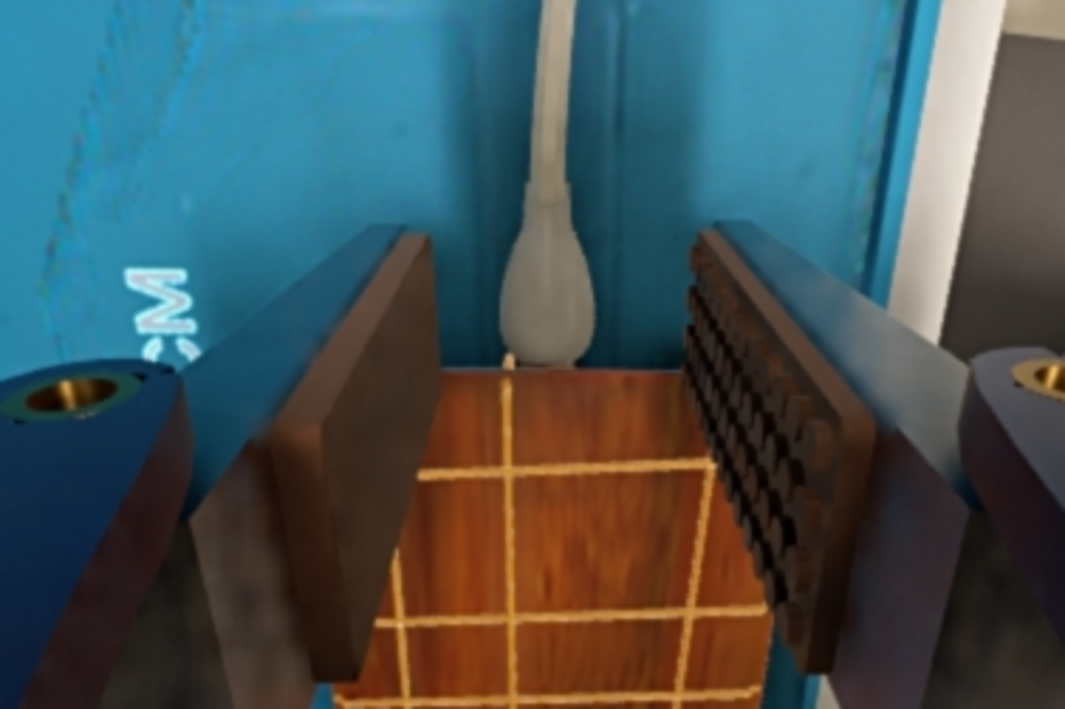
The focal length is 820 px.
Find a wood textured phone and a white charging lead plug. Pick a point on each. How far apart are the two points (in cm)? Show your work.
Wood textured phone: pixel (656, 518), depth ~ 13.0 cm
White charging lead plug: pixel (560, 289), depth ~ 11.4 cm
Gap across the image ~ 3.7 cm
Depth gap = 13.0 - 11.4 = 1.6 cm
Straight-line distance = sqrt(gap across the image**2 + depth gap**2) = sqrt(3.7**2 + 1.6**2) = 4.0 cm
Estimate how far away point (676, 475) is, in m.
0.127
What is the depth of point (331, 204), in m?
0.120
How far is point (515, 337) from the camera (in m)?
0.118
